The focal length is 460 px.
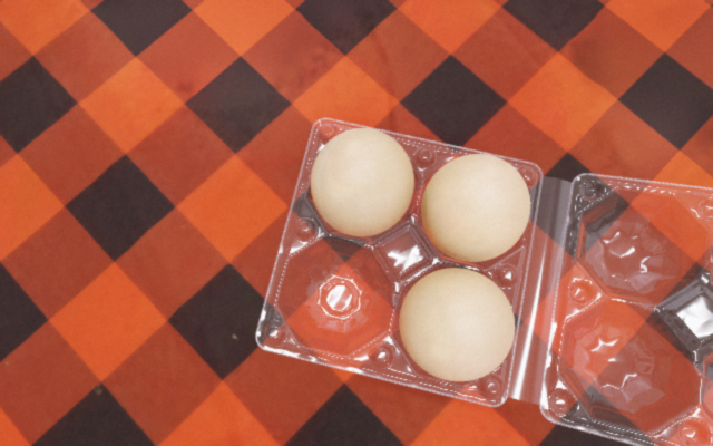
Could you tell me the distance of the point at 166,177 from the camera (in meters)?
0.236

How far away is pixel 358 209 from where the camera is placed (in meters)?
0.172

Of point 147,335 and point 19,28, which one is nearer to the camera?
point 147,335

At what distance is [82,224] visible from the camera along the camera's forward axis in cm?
23.2

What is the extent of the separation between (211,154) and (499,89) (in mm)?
157

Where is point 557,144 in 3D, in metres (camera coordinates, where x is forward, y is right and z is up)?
(0.238, 0.105, 0.041)

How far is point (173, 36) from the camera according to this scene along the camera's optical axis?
9.97 inches

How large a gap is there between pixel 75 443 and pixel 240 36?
0.718 ft

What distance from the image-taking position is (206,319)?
221 millimetres

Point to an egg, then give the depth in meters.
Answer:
(459, 199), 0.167 meters

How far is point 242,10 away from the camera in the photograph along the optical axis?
25.6 centimetres

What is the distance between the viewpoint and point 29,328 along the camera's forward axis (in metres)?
0.221

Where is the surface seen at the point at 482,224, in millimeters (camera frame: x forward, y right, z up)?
(166, 46, -1)

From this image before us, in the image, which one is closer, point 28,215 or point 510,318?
point 510,318

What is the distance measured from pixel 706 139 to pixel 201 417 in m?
0.289

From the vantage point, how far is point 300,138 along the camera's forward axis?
9.45 inches

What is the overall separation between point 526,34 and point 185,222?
209mm

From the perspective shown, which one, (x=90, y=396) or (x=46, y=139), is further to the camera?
(x=46, y=139)
